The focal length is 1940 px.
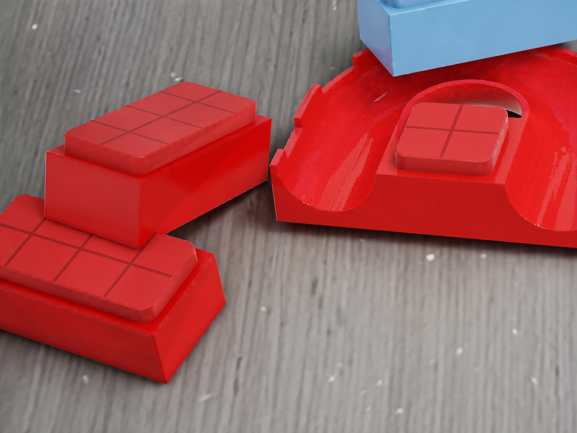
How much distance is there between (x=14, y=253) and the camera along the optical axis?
52.0 cm

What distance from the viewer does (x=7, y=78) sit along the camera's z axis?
2.022 feet

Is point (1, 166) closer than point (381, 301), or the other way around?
point (381, 301)

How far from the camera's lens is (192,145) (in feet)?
1.73

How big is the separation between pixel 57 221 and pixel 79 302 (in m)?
0.03

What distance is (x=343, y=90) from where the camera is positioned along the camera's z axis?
0.57 metres

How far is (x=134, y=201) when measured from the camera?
20.03 inches

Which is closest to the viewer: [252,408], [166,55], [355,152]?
[252,408]

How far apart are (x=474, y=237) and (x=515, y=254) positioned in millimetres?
12

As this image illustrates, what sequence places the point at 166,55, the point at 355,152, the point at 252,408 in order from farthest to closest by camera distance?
the point at 166,55
the point at 355,152
the point at 252,408

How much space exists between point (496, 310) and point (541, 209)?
1.23 inches

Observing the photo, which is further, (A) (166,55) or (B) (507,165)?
(A) (166,55)

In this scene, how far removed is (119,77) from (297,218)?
98mm

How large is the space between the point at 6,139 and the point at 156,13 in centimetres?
7.0

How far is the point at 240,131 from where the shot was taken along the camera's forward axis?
544 mm

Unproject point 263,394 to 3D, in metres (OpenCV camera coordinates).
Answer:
(-0.007, 0.046, 0.504)

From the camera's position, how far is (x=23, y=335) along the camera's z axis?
0.53 m

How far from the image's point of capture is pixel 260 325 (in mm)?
522

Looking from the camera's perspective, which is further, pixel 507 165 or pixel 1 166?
pixel 1 166

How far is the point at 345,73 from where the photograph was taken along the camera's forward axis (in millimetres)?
572

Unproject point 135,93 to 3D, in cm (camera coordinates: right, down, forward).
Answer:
(-4.8, -3.8, 60.2)

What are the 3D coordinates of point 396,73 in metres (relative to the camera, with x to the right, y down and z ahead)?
(0.031, -0.041, 0.556)

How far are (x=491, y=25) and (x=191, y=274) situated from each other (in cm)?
11.8
